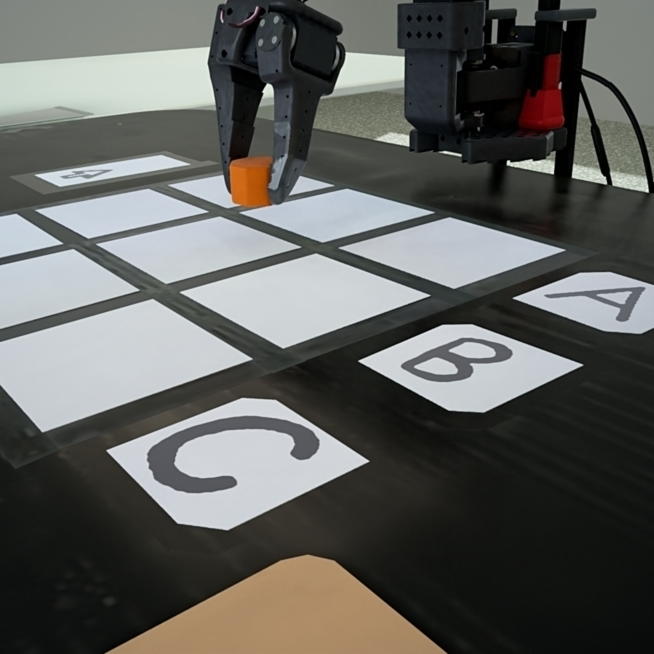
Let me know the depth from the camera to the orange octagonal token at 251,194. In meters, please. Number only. 0.409
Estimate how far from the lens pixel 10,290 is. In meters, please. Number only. 0.385
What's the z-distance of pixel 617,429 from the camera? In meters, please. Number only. 0.256
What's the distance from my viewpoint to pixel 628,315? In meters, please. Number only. 0.340
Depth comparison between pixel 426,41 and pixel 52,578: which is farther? pixel 426,41
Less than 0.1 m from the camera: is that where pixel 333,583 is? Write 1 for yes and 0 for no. 0
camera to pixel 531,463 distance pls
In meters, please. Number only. 0.239
